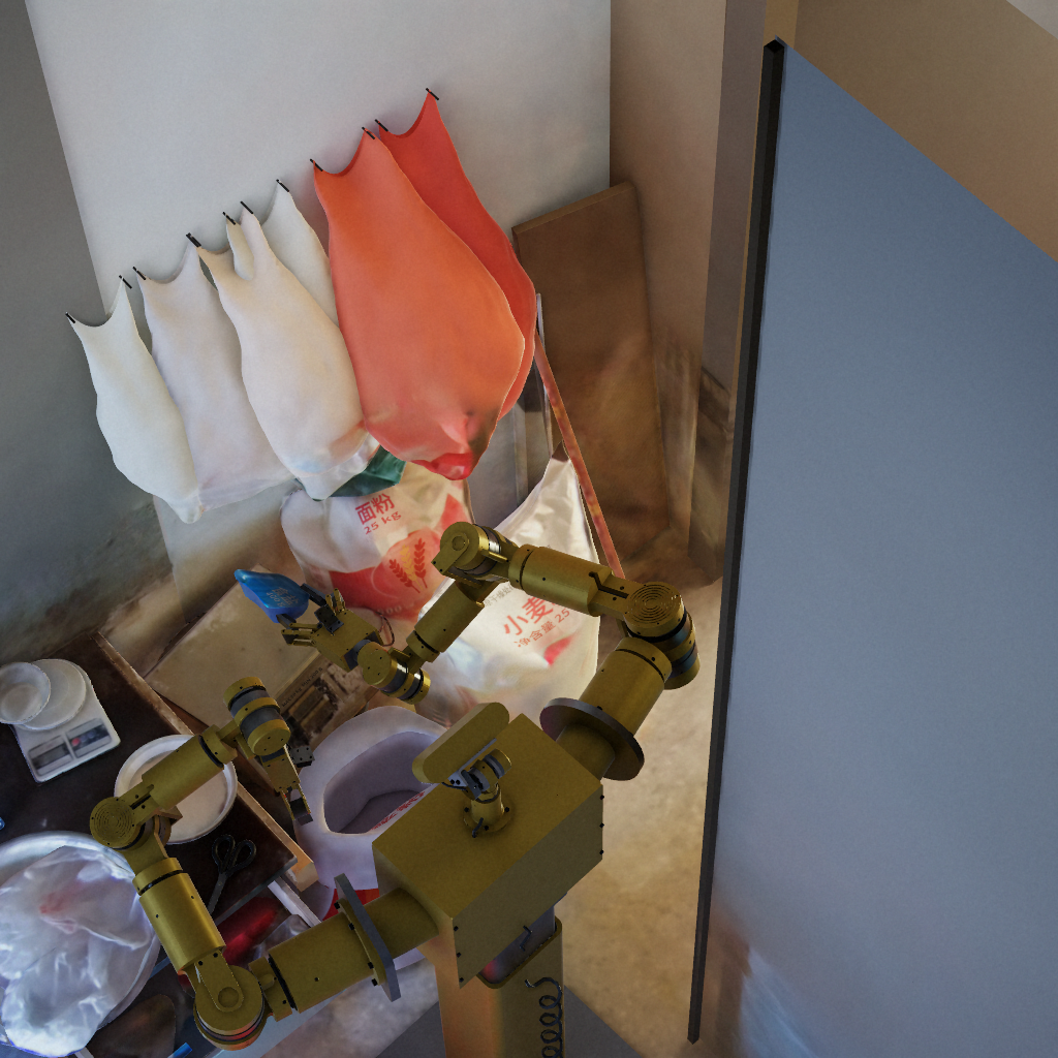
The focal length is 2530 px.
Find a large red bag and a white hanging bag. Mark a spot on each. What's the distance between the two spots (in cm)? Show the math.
Large red bag: at (445, 366), depth ≈ 412.3 cm
White hanging bag: at (302, 250), depth ≈ 404.8 cm
Difference across the image ≈ 29.0 cm
Depth difference = 412.3 - 404.8 = 7.5 cm
Straight-line distance = √(difference across the image² + depth difference²) = √(29.0² + 7.5²) = 30.0 cm
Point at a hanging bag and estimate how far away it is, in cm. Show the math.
Position in the image: (128, 398)
Edge pixels: (98, 423), (169, 395)
Size in pixels = √((169 - 98)² + (423 - 395)²) = 76 px
Real size ≈ 12.1 cm
Depth = focal length · real size / size in pixels = 2530 · 12.1 / 76 = 402.8 cm
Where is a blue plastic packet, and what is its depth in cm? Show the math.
Position in the image: (293, 602)
Edge pixels: (250, 570), (300, 616)
Size in pixels = √((300 - 250)² + (616 - 570)²) = 68 px
Real size ≈ 12.3 cm
Depth = focal length · real size / size in pixels = 2530 · 12.3 / 68 = 457.6 cm
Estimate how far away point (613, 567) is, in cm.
506.5
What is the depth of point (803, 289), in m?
2.798
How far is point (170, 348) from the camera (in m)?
4.007
